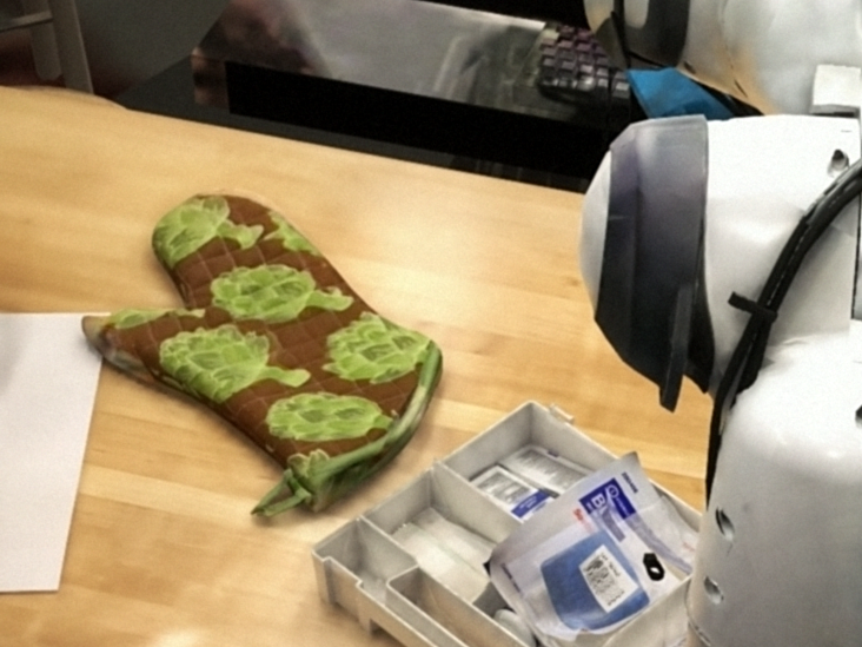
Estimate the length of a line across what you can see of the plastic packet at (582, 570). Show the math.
Actual size ≈ 6.9 cm
Edges: (555, 535), (624, 623)
Apparent size = √((624 − 555)² + (623 − 535)²) = 112 px
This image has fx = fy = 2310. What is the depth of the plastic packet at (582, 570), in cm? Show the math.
Depth = focal length × actual size / apparent size = 2310 × 6.9 / 112 = 142.3 cm
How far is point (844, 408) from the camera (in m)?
0.864
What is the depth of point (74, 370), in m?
1.652
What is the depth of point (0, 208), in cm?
179.8
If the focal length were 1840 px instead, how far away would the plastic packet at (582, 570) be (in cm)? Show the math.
Depth = focal length × actual size / apparent size = 1840 × 6.9 / 112 = 113.4 cm
